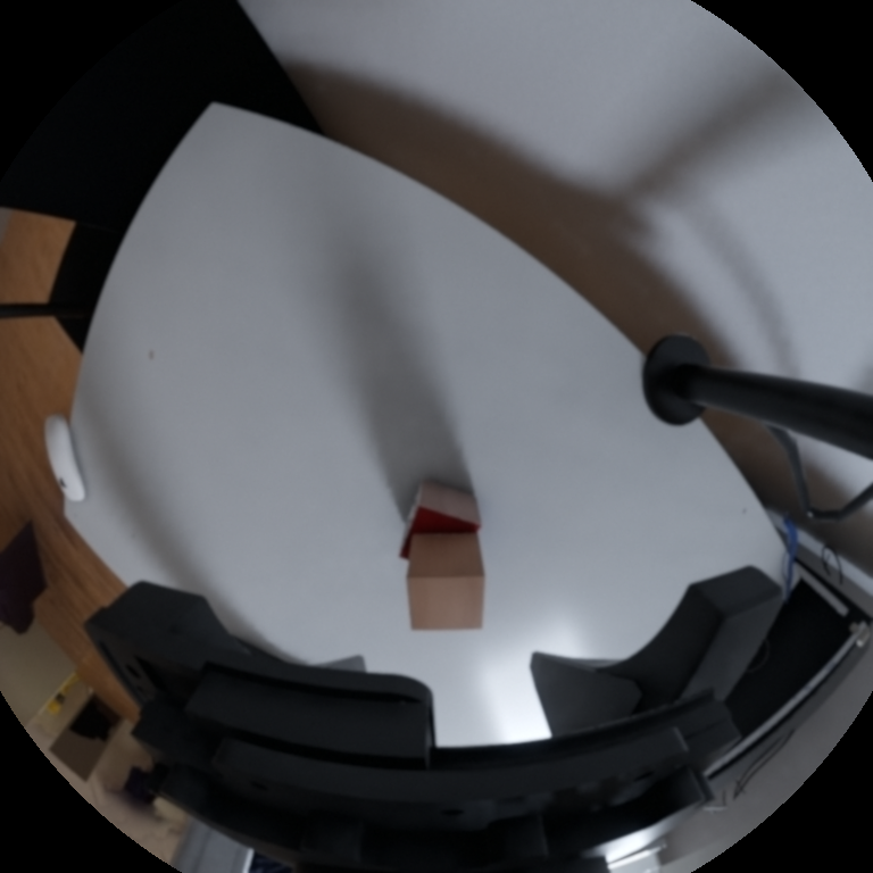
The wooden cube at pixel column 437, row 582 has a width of 0.038 m.
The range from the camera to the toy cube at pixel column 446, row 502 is 0.212 m.
